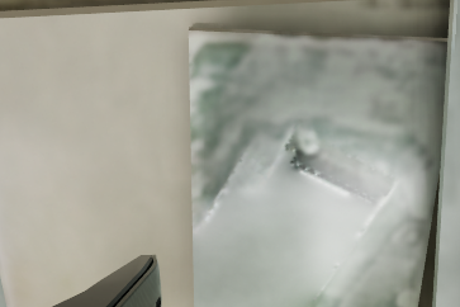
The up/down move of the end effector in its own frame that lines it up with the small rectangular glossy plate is 1.7 centimeters up.
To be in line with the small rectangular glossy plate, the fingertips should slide 0.5 centimeters to the right.
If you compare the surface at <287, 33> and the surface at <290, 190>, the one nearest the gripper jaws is the surface at <290, 190>.
